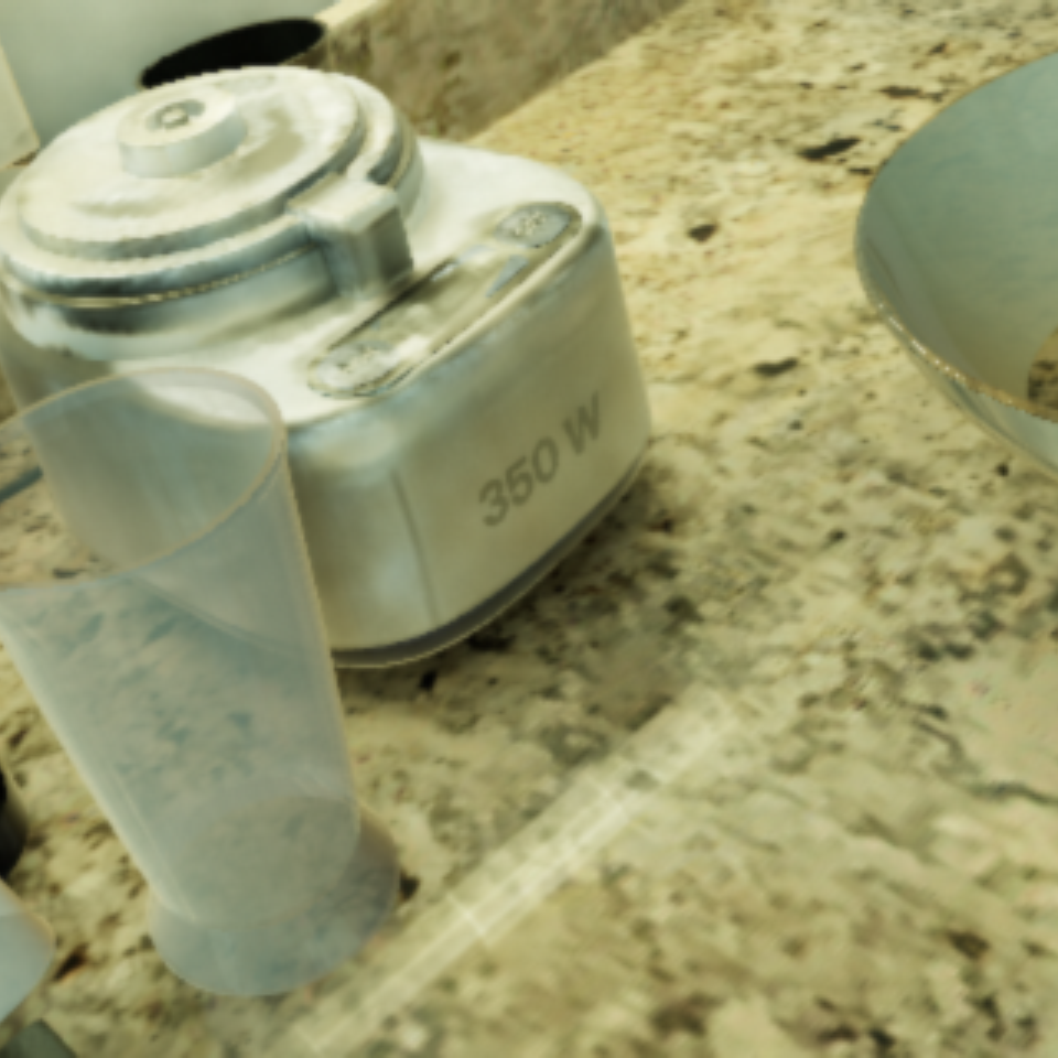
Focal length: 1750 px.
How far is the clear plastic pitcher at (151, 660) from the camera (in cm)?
55.8
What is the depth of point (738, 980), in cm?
52.5
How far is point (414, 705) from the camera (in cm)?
65.4
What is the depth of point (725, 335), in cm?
79.5
